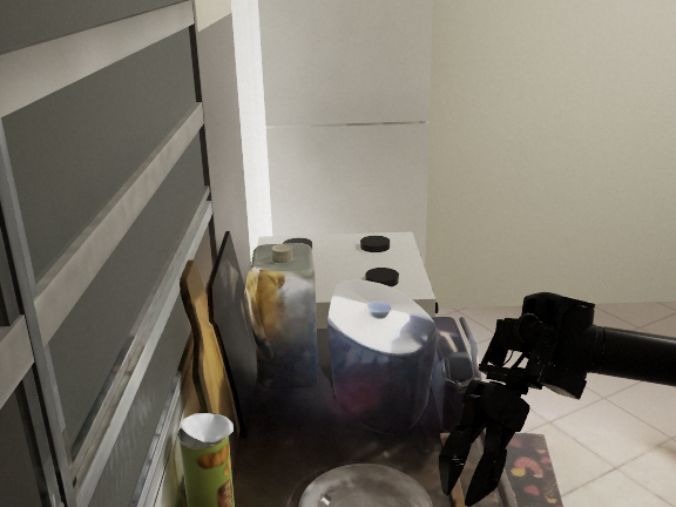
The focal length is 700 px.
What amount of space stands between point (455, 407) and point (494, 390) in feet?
1.246

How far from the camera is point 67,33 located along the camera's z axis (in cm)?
70.8

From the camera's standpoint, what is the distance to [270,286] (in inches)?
56.90

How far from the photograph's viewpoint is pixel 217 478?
1.071 meters

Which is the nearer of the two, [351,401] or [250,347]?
[351,401]

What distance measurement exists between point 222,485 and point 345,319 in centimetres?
43.9

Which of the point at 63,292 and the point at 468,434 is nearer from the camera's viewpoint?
the point at 63,292

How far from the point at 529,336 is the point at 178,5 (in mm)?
826

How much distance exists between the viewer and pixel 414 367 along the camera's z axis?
1311 millimetres

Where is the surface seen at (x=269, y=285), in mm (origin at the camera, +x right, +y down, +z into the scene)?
(-143, 68, 1444)

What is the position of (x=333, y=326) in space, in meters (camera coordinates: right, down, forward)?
(-0.008, 0.147, 1.393)

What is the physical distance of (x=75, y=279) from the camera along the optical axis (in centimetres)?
68.5

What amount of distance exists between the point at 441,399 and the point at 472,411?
39.6 cm

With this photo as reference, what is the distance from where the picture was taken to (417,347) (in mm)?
1311

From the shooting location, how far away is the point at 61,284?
0.648 m

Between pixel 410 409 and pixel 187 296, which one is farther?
pixel 410 409

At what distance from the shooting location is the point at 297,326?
58.41 inches
